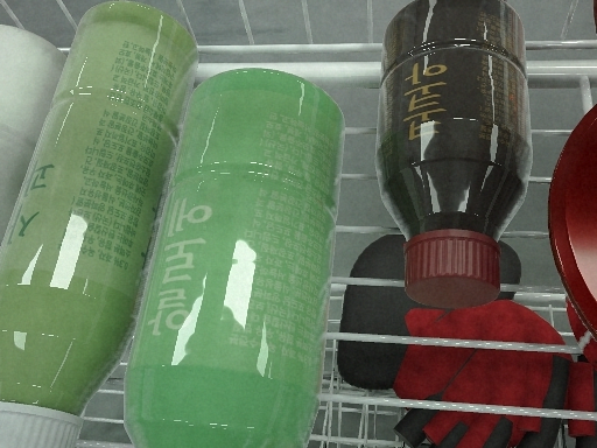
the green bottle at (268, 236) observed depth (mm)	193
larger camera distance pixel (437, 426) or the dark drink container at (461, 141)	pixel (437, 426)
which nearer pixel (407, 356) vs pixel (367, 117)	pixel (407, 356)
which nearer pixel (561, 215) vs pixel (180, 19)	pixel (561, 215)
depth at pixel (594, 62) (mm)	278
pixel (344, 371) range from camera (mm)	465
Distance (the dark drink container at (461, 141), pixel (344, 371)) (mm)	294
